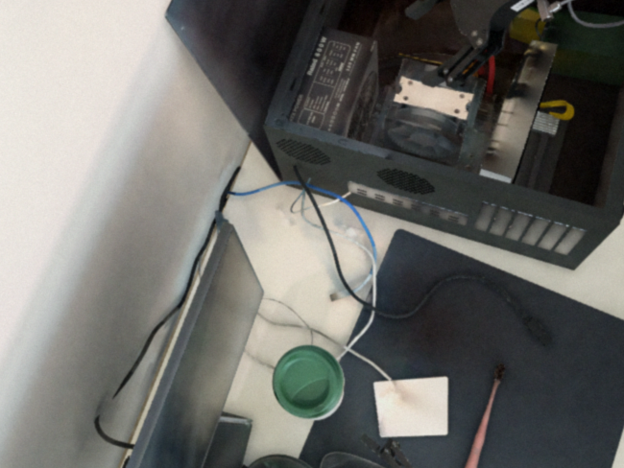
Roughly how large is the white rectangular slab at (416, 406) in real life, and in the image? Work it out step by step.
True size ≈ 8.7 cm
Edges: (376, 408), (447, 405)
Size in pixels = √((447 - 376)² + (408 - 405)²) = 71 px
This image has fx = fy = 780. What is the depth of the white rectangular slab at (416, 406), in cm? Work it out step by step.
Distance from the camera = focal length × true size / size in pixels = 780 × 8.7 / 71 = 95.6 cm
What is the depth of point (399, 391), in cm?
97.8
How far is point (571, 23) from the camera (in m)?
1.02
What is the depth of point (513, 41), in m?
1.10
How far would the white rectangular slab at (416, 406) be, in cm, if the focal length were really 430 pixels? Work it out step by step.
Distance from the camera = focal length × true size / size in pixels = 430 × 8.7 / 71 = 52.7 cm
